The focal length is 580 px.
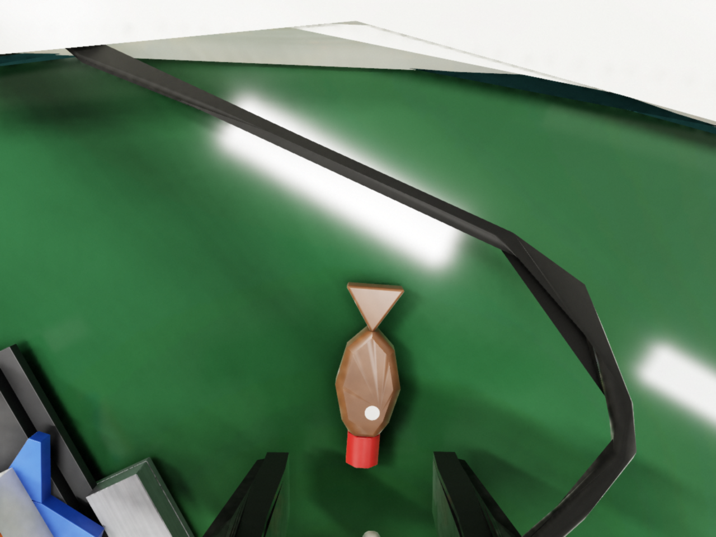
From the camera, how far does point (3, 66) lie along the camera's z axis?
18.9 centimetres

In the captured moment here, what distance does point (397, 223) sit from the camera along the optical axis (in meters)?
0.196

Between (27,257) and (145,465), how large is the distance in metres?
0.082

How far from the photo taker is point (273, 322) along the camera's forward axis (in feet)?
0.659

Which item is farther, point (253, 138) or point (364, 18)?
point (253, 138)

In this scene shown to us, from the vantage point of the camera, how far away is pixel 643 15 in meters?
0.153

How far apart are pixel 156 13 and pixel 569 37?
0.359 ft

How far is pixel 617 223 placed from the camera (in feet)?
0.645

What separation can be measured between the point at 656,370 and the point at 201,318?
0.528 feet

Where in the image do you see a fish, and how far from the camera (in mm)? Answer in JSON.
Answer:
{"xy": [367, 353], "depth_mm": 189}

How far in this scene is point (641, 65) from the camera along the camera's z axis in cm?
15.4

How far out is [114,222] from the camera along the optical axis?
196 mm

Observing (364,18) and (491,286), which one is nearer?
(364,18)

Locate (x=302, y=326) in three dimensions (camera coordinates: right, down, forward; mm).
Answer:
(-19, 20, 201)

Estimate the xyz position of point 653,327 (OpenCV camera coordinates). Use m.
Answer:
(0.103, 0.021, 0.201)

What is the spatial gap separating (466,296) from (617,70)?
0.275 ft

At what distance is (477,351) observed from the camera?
0.664 ft
